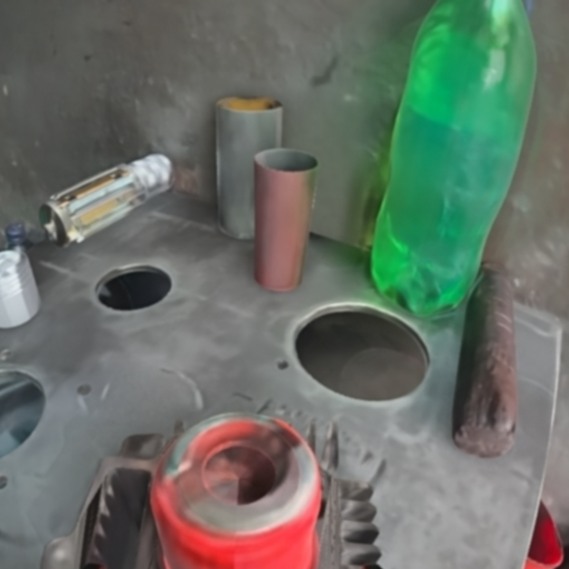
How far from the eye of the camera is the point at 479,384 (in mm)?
270

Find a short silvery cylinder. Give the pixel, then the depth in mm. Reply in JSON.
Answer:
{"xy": [7, 292], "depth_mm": 308}

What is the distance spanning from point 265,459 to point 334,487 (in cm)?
7.9

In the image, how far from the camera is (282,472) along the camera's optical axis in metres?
0.095

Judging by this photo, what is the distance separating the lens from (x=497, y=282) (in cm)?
35.9

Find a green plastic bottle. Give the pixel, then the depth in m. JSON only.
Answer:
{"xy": [480, 13], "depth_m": 0.240}

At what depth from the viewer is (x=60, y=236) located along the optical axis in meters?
0.398

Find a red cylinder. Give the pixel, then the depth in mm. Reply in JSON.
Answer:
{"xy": [261, 550], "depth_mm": 84}

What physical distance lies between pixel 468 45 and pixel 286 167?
0.159m

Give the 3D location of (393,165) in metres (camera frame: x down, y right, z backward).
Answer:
(-0.083, 0.075, -0.325)

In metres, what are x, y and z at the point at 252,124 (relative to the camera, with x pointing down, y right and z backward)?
(-0.126, -0.023, -0.370)

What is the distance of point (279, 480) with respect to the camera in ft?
0.308

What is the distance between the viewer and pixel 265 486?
0.095 m

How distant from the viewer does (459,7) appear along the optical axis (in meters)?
0.246

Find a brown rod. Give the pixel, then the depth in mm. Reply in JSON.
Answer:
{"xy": [489, 426], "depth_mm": 248}

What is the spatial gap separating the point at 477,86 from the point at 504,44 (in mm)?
32

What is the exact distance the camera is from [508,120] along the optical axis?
0.871 ft
